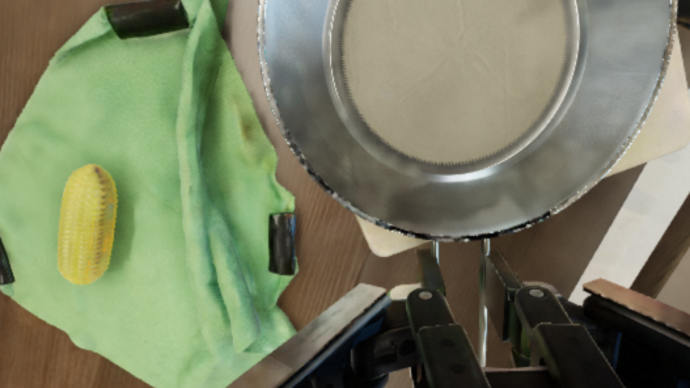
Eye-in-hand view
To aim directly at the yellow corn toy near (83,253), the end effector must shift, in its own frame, down.
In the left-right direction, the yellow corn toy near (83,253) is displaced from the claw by 23.7 cm to the left.
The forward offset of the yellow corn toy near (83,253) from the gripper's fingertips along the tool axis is 9.8 cm.
